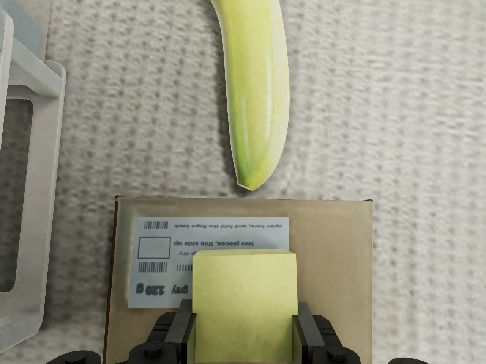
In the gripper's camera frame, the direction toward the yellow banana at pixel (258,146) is up.
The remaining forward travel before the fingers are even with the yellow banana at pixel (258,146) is eight centimetres.
